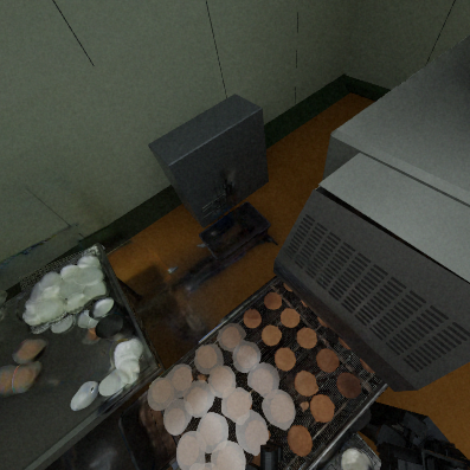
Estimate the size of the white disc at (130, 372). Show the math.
Real span ≈ 13.7 cm
Opposite edges: (123, 358), (134, 380)
Apparent span = √((134 - 123)² + (380 - 358)²) = 25 px
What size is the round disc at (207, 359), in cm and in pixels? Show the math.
Real span ≈ 13.7 cm
Opposite edges: (194, 359), (223, 359)
Apparent span = 223 - 194 = 29 px
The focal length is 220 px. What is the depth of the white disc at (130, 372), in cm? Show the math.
Distance from the camera = focal length × real span / apparent span = 220 × 13.7 / 25 = 120.6 cm
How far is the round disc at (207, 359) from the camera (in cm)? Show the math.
Distance from the camera = focal length × real span / apparent span = 220 × 13.7 / 29 = 103.9 cm
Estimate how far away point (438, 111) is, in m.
0.871
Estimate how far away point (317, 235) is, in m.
0.860
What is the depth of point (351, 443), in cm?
105.7
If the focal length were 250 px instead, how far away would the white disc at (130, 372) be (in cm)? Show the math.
Distance from the camera = focal length × real span / apparent span = 250 × 13.7 / 25 = 137.0 cm
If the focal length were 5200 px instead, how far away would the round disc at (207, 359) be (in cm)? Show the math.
Distance from the camera = focal length × real span / apparent span = 5200 × 13.7 / 29 = 2456.6 cm
